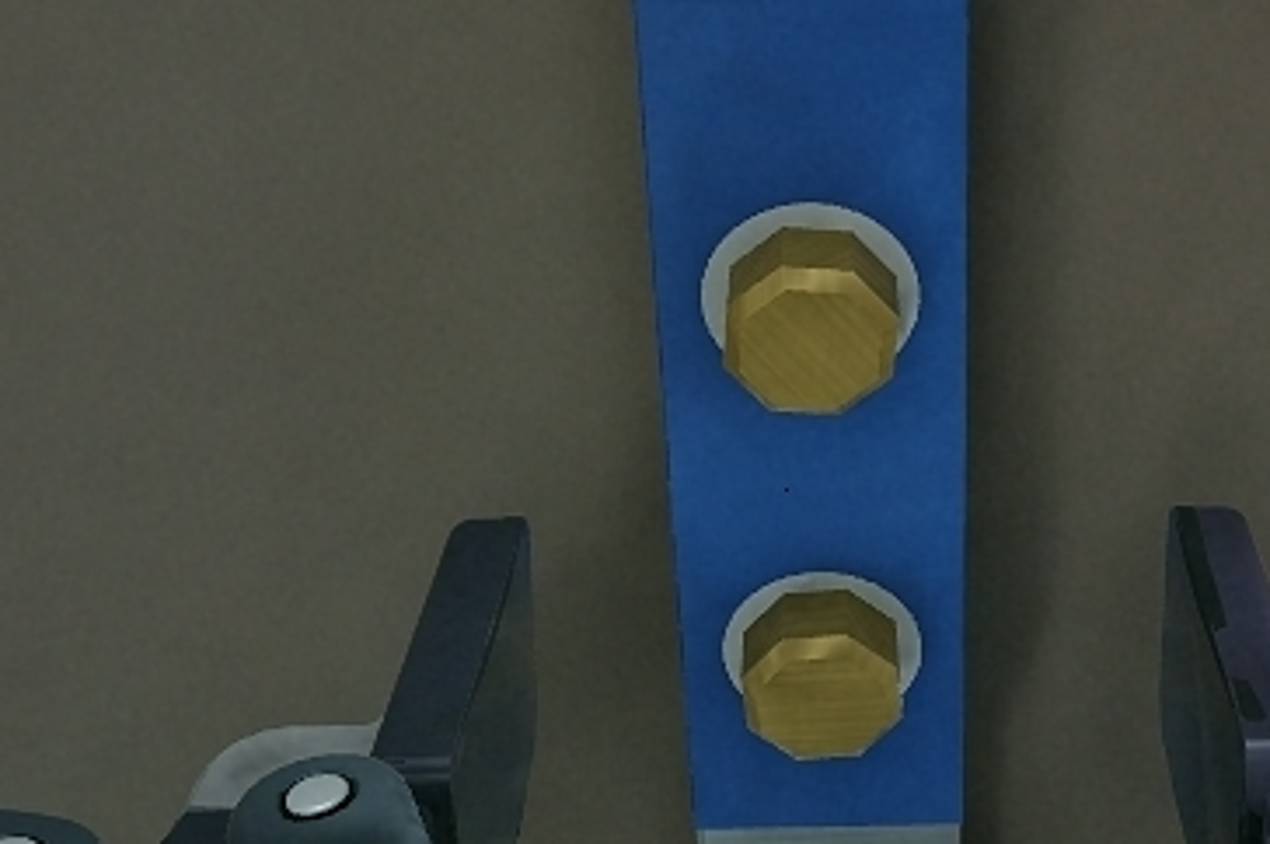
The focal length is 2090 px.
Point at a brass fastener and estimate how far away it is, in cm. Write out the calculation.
Position in the image: (783, 336)
Edges: (805, 410), (819, 230)
Size in the image = √((819 - 805)² + (410 - 230)²) = 181 px
True size ≈ 1.7 cm
Distance = focal length · true size / size in the image = 2090 · 1.7 / 181 = 19.6 cm
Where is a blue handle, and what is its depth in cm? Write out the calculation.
Position in the image: (821, 116)
Edges: (660, 366), (966, 366)
Size in the image = 966 - 660 = 306 px
True size ≈ 3.0 cm
Distance = focal length · true size / size in the image = 2090 · 3.0 / 306 = 20.5 cm
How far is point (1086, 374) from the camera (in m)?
0.234
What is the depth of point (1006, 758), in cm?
26.0
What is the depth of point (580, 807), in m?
0.263
